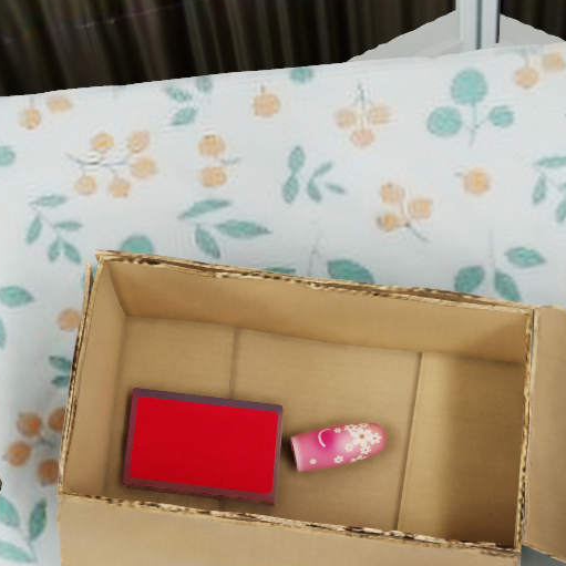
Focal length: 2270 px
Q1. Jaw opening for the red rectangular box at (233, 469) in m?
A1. 0.08

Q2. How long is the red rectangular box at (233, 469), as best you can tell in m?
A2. 0.13

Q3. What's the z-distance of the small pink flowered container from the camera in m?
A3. 1.85

